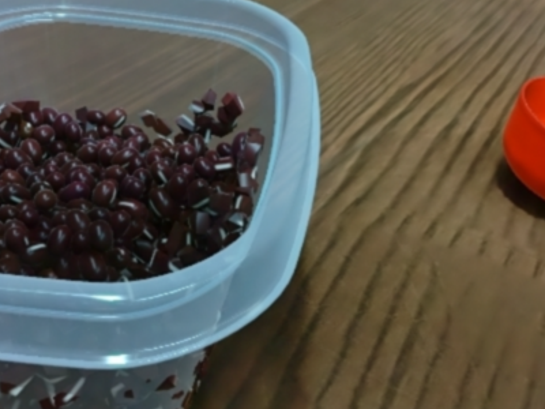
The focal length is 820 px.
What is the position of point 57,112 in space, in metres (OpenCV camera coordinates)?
(-0.073, -0.031, 0.280)

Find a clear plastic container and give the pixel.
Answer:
(29, 29)

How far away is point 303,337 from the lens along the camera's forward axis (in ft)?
0.819

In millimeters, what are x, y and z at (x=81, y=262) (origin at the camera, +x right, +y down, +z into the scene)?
(-48, 14, 205)

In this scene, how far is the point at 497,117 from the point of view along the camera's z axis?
38.3cm

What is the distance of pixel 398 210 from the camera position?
311 mm

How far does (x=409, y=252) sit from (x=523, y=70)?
0.187 meters

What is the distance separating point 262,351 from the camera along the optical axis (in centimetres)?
24.3

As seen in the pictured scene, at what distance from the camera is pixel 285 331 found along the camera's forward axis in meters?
0.251

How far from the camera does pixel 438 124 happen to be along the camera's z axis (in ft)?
1.218

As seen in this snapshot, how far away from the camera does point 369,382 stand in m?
0.237

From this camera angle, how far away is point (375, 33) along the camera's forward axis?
0.454 m
